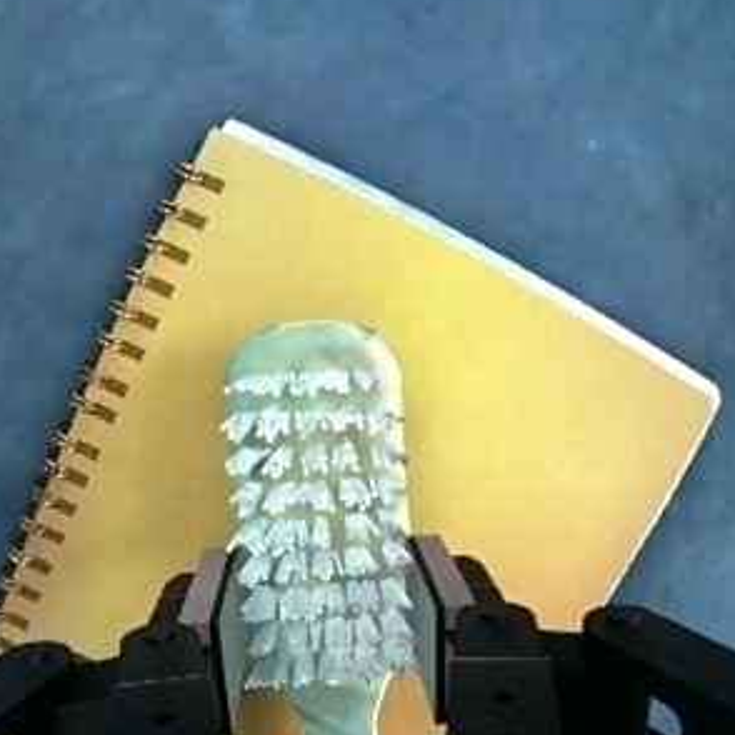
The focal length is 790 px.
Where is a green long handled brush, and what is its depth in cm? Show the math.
Pixel: (308, 553)
Edges: (227, 546), (409, 534)
Apparent span = √((409 − 227)² + (546 − 534)²) = 182 px
True span ≈ 3.3 cm
Distance from the camera = focal length × true span / apparent span = 790 × 3.3 / 182 = 14.3 cm
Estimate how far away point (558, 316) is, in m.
0.19
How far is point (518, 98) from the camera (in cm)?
18.5
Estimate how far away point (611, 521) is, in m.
0.20
